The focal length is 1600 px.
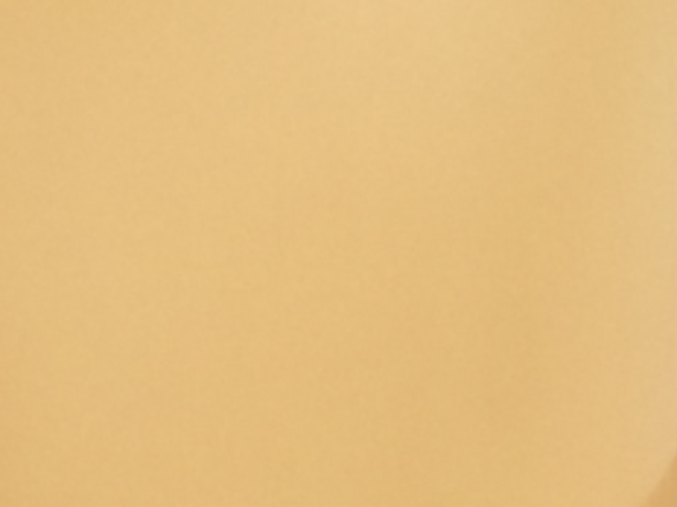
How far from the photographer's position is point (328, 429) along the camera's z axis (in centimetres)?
5.2

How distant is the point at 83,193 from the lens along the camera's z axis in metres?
0.05

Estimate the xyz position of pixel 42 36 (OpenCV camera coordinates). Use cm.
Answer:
(-0.9, -0.6, 4.6)

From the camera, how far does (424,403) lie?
0.05m

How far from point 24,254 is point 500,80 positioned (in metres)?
0.02

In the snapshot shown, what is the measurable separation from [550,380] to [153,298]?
15 mm

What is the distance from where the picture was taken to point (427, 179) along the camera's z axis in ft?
0.17

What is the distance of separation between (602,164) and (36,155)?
0.02 meters

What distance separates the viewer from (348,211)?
50 millimetres

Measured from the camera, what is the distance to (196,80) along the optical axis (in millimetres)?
47

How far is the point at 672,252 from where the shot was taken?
6.1 centimetres

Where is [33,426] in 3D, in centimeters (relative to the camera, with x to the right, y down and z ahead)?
(-1.0, 0.5, 5.0)

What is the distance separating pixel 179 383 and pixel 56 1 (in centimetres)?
1.3

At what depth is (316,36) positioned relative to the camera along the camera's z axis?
1.86 inches

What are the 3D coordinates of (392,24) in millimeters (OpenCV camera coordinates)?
(2, -7, 48)

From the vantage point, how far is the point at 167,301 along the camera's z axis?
1.94 inches
